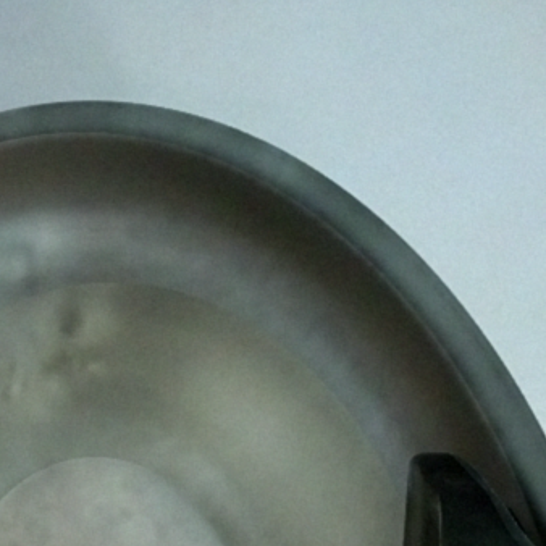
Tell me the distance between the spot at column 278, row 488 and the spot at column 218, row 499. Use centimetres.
1.6 centimetres

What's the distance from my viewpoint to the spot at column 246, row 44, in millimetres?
214 millimetres

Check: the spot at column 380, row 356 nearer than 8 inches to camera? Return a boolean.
true

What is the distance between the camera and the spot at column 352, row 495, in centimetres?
14.2 centimetres

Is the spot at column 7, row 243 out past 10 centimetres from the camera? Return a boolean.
true

